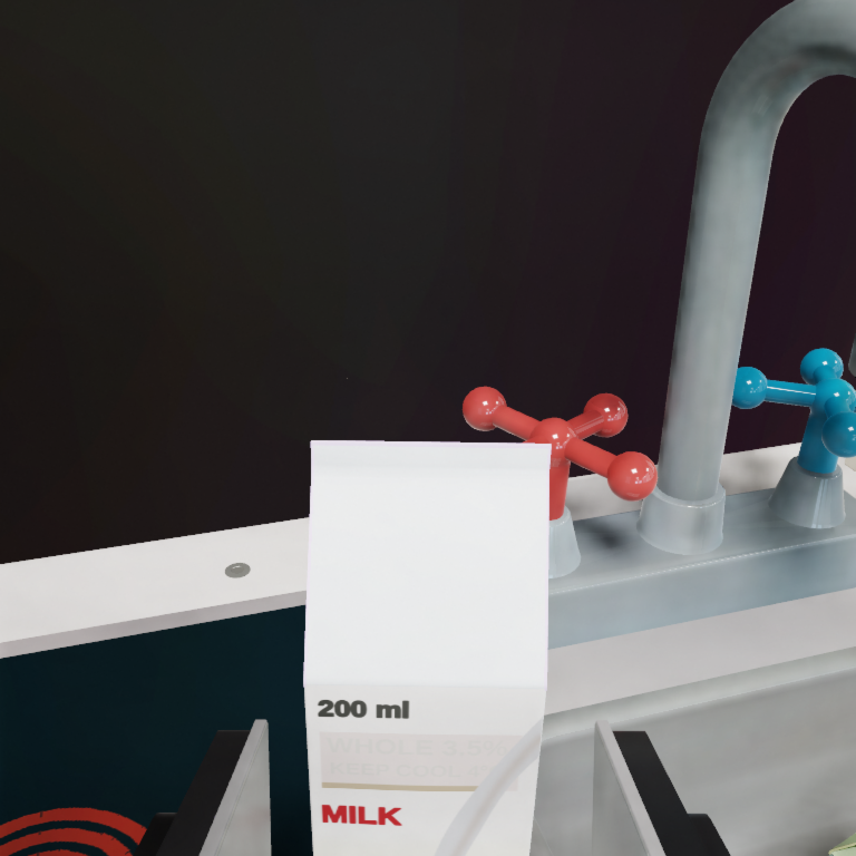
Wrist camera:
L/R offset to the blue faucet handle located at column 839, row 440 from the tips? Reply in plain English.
Measured left/right from the fingertips, the blue faucet handle located at column 839, row 440 sits 10.8 cm to the right.
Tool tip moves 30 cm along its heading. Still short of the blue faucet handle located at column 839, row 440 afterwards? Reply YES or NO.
NO
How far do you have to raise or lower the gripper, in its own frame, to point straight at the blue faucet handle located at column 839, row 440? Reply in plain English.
The up/down move of the end effector in its own frame that lines it up with the blue faucet handle located at column 839, row 440 is 4.5 cm up.
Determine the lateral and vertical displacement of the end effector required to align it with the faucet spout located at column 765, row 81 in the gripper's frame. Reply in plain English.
The alignment correction needed for the faucet spout located at column 765, row 81 in the end effector's frame is 7.3 cm to the right and 12.8 cm up.
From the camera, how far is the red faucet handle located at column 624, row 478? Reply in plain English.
From the lens, the red faucet handle located at column 624, row 478 is about 22.9 cm away.
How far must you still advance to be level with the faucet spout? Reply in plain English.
The axial distance from the jaws to the faucet spout is 7.3 cm.
